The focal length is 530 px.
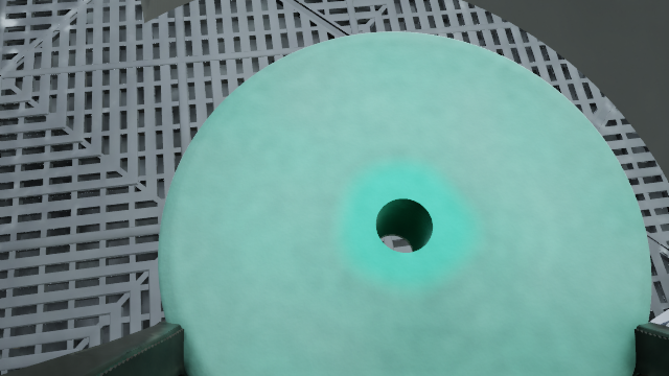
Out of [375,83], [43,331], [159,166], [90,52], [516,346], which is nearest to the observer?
[516,346]

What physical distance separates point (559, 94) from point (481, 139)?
0.023m

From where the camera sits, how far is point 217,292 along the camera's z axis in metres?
0.102

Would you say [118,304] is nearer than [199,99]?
Yes

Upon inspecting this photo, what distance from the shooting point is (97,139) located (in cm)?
39.5

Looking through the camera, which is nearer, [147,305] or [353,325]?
[353,325]

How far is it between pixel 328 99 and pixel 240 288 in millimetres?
46

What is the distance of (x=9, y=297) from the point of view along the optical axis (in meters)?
0.351

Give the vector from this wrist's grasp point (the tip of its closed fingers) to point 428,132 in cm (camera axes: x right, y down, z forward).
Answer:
(0.6, -4.5, 0.2)

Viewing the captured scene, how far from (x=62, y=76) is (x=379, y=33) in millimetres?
366

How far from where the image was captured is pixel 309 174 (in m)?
0.111

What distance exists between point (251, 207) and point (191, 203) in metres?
0.012

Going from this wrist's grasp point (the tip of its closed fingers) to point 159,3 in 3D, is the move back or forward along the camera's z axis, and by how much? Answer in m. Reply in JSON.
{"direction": "back", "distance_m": 0.096}

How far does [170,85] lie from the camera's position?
1.370 ft

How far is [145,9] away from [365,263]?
0.091 m

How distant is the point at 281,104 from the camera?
118 millimetres

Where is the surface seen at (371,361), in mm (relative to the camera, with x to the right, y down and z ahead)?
(7, 32, 97)

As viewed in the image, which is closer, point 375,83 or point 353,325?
point 353,325

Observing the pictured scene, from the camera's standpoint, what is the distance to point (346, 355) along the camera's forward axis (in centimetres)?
9.7

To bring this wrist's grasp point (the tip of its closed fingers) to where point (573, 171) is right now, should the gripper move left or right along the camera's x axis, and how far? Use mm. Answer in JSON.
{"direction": "right", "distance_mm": 36}

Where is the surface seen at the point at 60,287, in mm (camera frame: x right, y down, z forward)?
(-189, 69, 362)

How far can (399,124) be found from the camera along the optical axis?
116mm

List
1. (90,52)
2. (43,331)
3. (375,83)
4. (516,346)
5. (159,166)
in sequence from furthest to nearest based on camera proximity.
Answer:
1. (90,52)
2. (159,166)
3. (43,331)
4. (375,83)
5. (516,346)

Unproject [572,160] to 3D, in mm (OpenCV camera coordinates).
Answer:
(51, -6, 112)

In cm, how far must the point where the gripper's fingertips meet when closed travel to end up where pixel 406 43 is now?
6.8

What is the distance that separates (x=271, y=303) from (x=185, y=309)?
0.054ft

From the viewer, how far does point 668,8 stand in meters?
0.017
